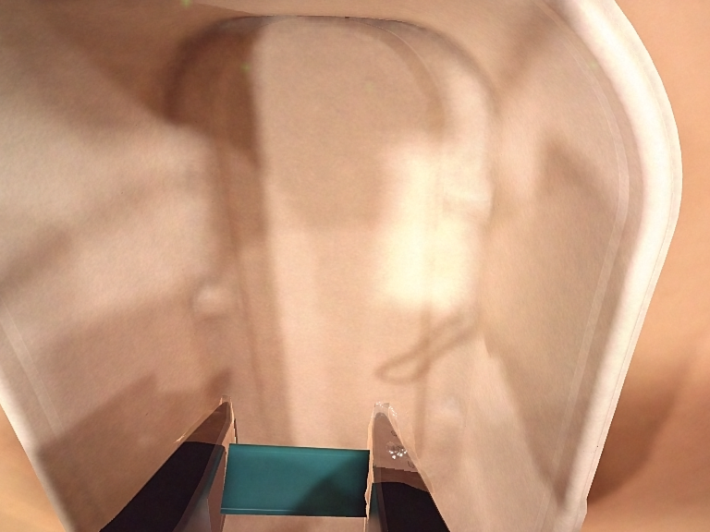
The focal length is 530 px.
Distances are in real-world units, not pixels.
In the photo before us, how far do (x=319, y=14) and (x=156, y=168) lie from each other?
52 mm

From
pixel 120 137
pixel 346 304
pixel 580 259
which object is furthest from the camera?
pixel 346 304

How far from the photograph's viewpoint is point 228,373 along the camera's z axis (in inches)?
6.56

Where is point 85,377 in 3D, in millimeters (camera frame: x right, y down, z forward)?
(-59, 24, 120)

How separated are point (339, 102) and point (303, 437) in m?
0.110

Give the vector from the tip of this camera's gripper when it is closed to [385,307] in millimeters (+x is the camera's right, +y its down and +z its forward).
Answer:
(18, -22, 41)

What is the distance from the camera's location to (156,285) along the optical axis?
0.134m

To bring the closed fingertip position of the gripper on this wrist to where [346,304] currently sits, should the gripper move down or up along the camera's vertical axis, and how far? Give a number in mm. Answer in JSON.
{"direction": "up", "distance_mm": 23}

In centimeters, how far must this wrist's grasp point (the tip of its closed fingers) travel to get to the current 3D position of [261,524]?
9.5

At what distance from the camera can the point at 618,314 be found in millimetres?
76

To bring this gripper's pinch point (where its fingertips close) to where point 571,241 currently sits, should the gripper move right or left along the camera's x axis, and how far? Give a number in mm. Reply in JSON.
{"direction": "right", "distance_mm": 46}

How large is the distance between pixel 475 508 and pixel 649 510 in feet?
0.229

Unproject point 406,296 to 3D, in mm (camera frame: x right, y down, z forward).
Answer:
(14, 8, 140)

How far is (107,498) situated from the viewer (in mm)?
133

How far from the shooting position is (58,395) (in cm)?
11.4

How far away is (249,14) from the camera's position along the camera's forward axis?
108mm

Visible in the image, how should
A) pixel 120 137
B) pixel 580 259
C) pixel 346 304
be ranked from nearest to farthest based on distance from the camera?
pixel 580 259 → pixel 120 137 → pixel 346 304

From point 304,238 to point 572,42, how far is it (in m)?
0.085

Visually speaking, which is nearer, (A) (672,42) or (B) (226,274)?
(A) (672,42)

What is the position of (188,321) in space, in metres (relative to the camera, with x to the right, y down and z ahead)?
(-0.046, 0.015, 0.148)

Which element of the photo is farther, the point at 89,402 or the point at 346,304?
the point at 346,304

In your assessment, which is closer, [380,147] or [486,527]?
[380,147]

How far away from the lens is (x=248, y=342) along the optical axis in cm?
15.9

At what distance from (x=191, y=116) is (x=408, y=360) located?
86 mm

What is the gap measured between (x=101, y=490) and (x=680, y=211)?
0.153 metres

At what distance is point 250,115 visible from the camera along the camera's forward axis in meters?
0.120

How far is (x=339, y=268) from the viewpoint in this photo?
138 mm
